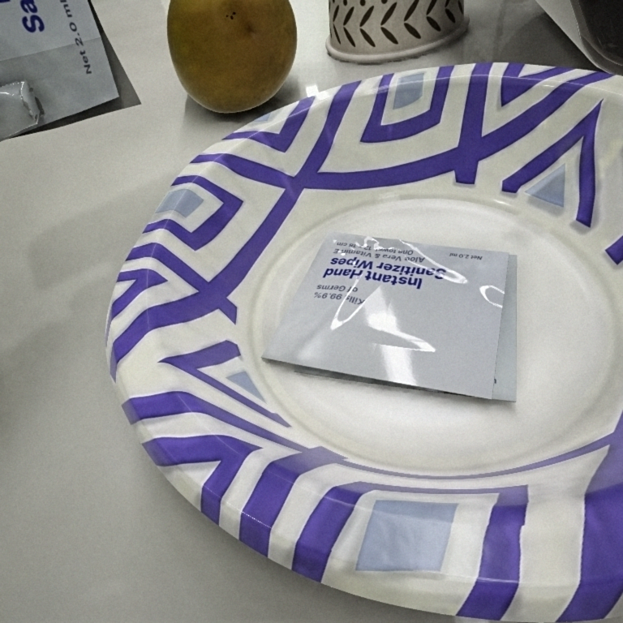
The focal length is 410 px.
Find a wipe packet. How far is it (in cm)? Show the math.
Location: (420, 317)
Opposite edges: (292, 300), (500, 326)
Size in the image = √((500 - 292)² + (326 - 300)²) = 210 px
True size ≈ 5.8 cm
Depth = focal length × true size / size in the image = 410 × 5.8 / 210 = 11.3 cm
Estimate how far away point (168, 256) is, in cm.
10.4
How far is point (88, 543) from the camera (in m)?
0.096
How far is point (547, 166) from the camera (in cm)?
12.4
